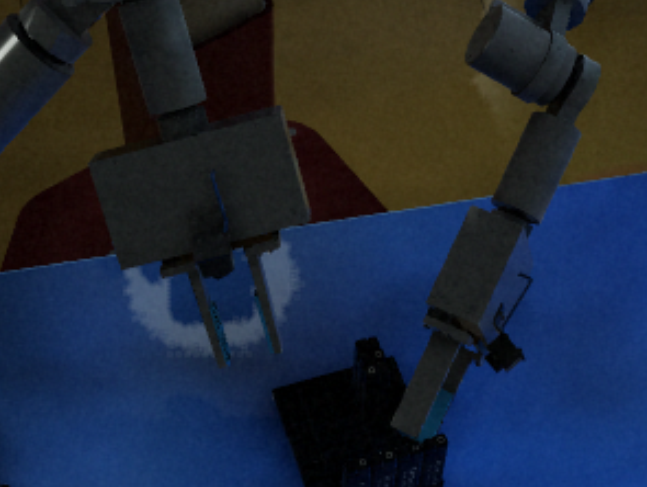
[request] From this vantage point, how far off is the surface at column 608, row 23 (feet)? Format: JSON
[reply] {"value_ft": 9.0}
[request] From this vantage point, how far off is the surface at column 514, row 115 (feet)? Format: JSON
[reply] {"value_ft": 8.6}
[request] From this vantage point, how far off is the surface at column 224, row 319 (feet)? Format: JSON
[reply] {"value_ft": 4.4}
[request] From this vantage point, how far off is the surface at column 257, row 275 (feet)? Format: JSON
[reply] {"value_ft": 3.8}
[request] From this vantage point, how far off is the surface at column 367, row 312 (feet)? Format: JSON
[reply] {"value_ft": 4.4}
